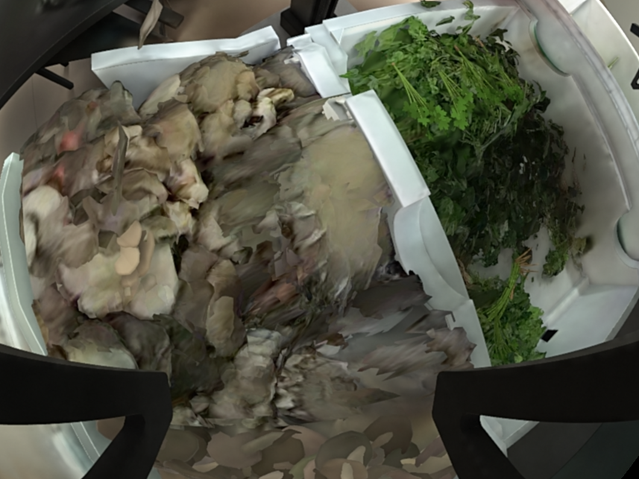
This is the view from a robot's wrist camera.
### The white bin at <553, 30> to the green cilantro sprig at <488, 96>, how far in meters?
0.237

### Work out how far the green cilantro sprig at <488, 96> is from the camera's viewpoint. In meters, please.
0.312

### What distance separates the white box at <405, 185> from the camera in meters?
0.200

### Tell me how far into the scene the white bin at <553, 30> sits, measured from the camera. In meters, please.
0.272

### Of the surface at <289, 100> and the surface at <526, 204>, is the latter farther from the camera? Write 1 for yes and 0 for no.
1

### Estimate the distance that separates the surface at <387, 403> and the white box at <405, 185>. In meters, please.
0.218

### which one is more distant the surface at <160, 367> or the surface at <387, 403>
surface at <387, 403>

